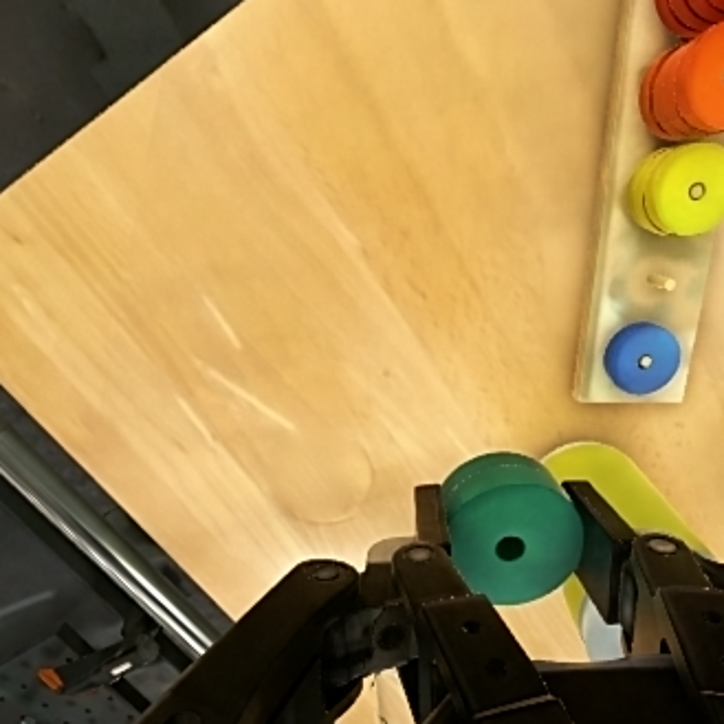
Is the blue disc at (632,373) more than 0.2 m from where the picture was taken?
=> yes
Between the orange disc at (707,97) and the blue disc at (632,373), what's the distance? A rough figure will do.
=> roughly 0.13 m
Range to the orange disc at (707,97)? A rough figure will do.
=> roughly 0.22 m
